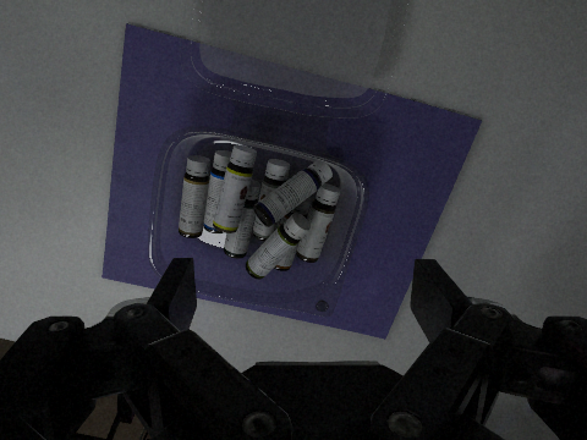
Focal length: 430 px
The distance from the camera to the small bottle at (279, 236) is 392 mm.
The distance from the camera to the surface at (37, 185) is 420 mm.
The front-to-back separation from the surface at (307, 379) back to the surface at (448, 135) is 310 mm.
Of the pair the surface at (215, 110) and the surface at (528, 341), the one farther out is the surface at (215, 110).
